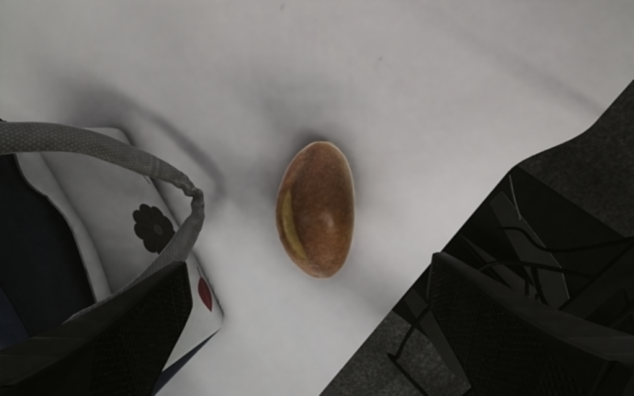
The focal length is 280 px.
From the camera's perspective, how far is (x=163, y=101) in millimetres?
289

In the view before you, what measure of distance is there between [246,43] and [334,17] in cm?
8.2

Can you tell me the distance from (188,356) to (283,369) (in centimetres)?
9.8

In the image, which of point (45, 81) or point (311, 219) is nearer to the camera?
point (311, 219)

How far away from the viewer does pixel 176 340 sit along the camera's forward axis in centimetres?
10.6

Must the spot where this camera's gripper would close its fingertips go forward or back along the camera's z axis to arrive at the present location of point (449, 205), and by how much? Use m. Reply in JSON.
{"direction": "forward", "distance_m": 0.120}

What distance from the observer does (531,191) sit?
2.315ft

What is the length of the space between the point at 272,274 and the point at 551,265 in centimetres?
38.6

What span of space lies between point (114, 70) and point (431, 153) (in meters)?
0.33

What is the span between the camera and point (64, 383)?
0.06m

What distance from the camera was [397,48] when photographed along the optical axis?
9.11 inches

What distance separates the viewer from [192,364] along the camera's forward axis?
0.33 meters

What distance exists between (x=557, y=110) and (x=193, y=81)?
0.31 metres

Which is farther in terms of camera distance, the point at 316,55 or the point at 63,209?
the point at 316,55

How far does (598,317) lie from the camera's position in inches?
27.97

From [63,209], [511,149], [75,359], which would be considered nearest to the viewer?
[75,359]

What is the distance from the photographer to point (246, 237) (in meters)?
0.29

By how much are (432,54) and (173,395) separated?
458 millimetres

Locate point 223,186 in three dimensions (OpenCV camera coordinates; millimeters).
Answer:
(-95, -12, 287)

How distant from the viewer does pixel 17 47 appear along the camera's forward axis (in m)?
0.32

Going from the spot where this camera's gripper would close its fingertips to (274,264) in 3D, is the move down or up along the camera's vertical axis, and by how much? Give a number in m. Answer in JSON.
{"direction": "down", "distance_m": 0.034}

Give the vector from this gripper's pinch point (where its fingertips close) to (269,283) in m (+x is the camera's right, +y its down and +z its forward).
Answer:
(-0.045, 0.055, 0.171)

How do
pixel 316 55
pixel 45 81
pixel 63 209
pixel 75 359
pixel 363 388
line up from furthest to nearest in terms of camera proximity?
pixel 363 388
pixel 45 81
pixel 316 55
pixel 63 209
pixel 75 359

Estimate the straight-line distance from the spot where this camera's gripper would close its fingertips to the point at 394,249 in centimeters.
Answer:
15.5

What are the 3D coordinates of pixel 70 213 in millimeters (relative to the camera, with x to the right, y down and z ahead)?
(-183, 11, 211)

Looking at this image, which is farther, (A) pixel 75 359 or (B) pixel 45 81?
(B) pixel 45 81

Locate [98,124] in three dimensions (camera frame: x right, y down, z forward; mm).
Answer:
(-241, -81, 311)
